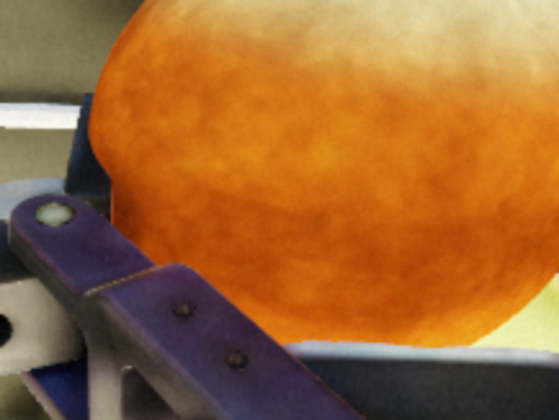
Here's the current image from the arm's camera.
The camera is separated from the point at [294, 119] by 11.3 centimeters.
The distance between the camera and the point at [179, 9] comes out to 12.6 centimeters.
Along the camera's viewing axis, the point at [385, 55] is 11.4 centimeters out.
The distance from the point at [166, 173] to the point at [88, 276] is 2.2 centimeters.
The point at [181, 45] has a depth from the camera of 12.2 centimeters.
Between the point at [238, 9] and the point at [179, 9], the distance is 1.1 centimeters.
